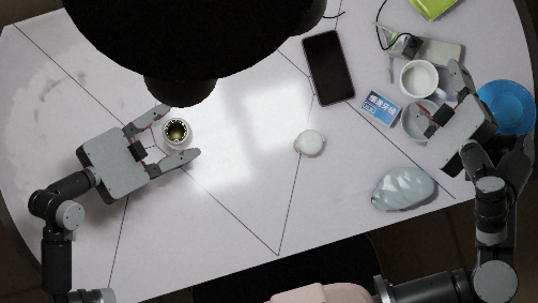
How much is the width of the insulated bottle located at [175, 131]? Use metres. Approximately 0.07 m.
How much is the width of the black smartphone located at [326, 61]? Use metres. Approximately 0.09 m.
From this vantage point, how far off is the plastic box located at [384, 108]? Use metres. Approximately 4.56 m.
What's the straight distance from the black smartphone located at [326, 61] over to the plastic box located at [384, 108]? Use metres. Approximately 0.17 m.
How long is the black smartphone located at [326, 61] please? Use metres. Approximately 0.17 m.
